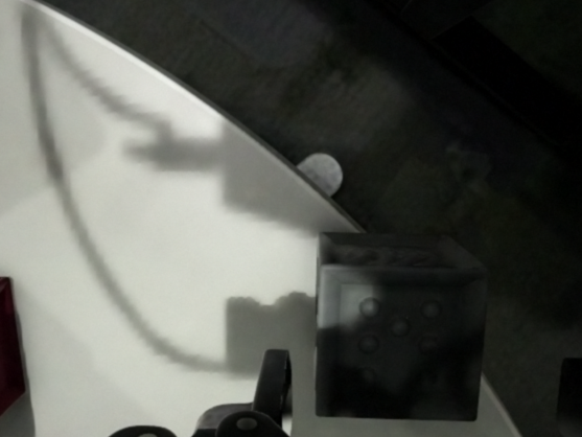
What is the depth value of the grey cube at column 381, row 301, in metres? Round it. roughly 0.18 m
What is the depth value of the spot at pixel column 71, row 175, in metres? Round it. roughly 0.23 m
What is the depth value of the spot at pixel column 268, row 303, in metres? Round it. roughly 0.24 m
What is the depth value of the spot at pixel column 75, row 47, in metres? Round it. roughly 0.22 m
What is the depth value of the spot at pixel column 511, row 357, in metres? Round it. roughly 1.01 m
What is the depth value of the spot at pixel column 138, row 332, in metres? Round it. roughly 0.24 m
